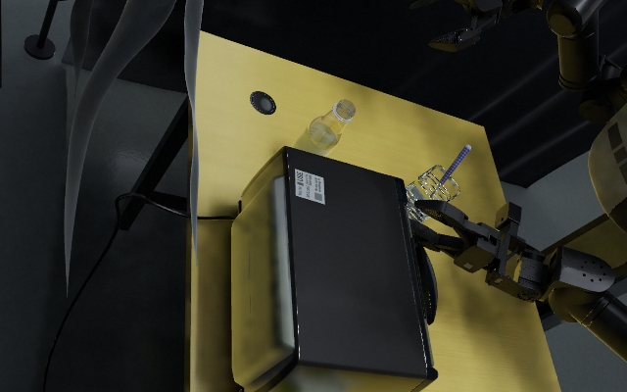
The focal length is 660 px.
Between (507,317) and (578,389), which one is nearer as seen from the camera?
(507,317)

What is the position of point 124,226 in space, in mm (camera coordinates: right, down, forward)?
(-520, 85, 1810)

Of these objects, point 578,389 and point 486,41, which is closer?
point 486,41

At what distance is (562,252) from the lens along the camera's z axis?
1156 mm

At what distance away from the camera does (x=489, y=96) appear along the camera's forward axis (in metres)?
2.318

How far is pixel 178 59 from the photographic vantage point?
203.5 cm

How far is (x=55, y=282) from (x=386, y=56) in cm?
122.1

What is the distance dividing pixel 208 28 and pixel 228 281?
1049 mm

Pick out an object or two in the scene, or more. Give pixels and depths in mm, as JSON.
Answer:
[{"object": "black power cord", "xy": [140, 195], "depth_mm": 1045}, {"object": "spoon", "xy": [465, 149], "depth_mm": 1341}, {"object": "clear container", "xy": [314, 139], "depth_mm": 1187}, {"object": "black electric oven", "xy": [328, 327], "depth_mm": 878}, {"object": "grey strip", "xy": [150, 14], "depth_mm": 1361}]

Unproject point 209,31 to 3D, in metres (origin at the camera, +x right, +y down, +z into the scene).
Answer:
(-0.305, -0.480, 1.918)

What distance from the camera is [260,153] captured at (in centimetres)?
126.2

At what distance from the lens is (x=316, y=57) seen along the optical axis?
83.99 inches

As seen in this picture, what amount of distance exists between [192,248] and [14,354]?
72.1cm

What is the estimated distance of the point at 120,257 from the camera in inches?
70.09

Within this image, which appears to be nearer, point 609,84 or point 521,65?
point 609,84

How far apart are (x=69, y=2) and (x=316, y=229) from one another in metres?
1.600

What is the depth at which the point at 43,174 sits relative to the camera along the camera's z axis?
5.870 ft

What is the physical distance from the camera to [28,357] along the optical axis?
5.022ft
